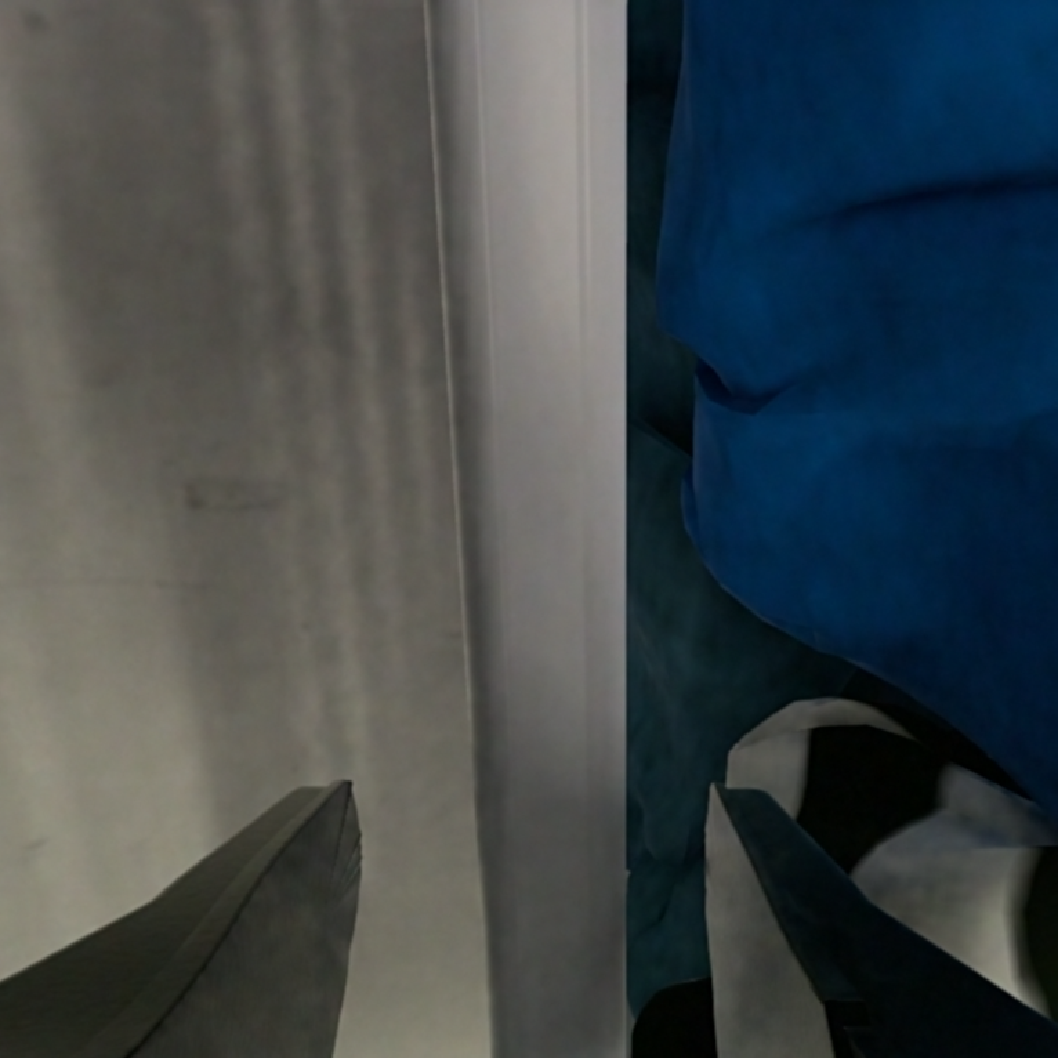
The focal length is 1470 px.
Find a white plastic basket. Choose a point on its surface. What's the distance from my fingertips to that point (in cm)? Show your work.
Where the fingertips would meet: pixel (529, 769), depth ~ 13.9 cm
White plastic basket: pixel (562, 397), depth ~ 10.3 cm
Ahead = object depth - fingertip depth = 10.3 - 13.9 = -3.6 cm
Right of the fingertips ~ 0.4 cm
Down from the fingertips ~ -3.2 cm
Distance = sqrt(ahead**2 + right**2 + down**2) = sqrt((-3.6)**2 + 0.4**2 + (-3.2)**2) = 4.8 cm
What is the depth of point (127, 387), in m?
0.202
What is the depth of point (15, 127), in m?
0.183
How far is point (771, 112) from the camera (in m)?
0.115
